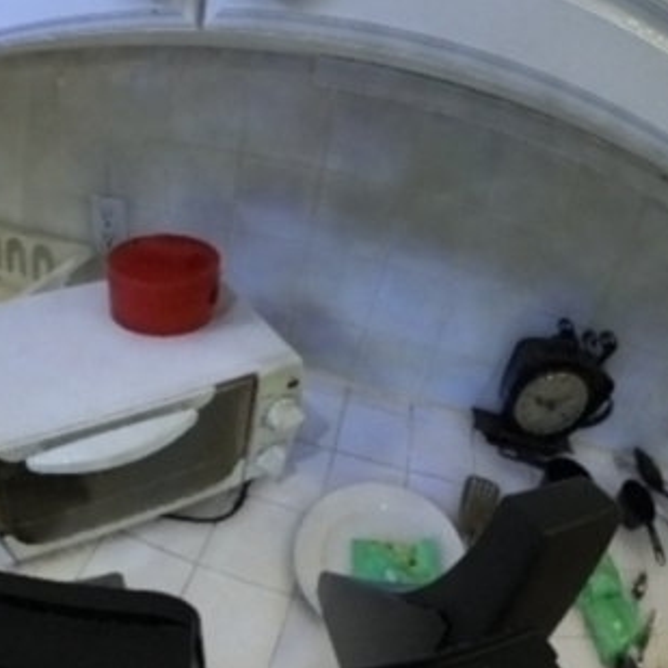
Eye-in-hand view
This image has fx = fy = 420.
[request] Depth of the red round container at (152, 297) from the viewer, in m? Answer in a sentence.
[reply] From the viewpoint of this photo, the red round container at (152, 297) is 0.355 meters away.
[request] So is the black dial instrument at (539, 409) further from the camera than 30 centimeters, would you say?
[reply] yes
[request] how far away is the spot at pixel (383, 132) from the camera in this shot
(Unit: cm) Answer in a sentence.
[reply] The spot at pixel (383, 132) appears at a camera distance of 48.6 centimeters.
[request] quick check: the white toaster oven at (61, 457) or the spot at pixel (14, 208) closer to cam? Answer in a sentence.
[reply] Comparing the white toaster oven at (61, 457) and the spot at pixel (14, 208), the smaller distance from the camera belongs to the white toaster oven at (61, 457).
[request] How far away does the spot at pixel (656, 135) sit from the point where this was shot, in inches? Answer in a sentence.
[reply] The spot at pixel (656, 135) appears at a camera distance of 7.0 inches.
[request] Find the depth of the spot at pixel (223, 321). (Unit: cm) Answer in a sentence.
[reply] The range from the camera to the spot at pixel (223, 321) is 43.2 centimeters.
